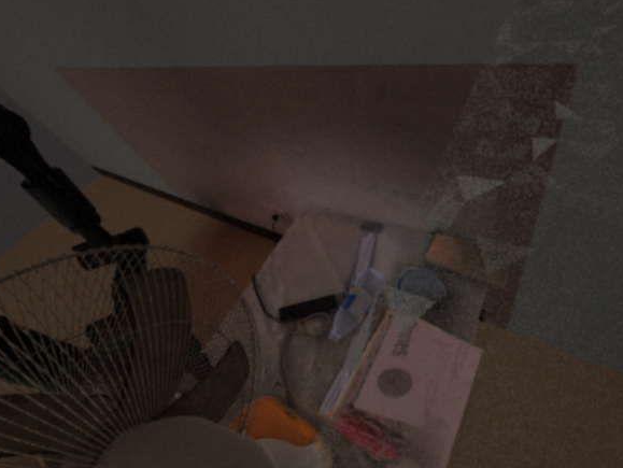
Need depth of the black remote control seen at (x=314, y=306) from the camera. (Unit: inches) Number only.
33.5
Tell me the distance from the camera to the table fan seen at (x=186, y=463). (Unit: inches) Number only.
12.9
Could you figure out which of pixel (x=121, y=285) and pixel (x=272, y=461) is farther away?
pixel (x=121, y=285)
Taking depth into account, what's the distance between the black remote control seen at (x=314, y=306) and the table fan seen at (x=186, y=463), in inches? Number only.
21.3
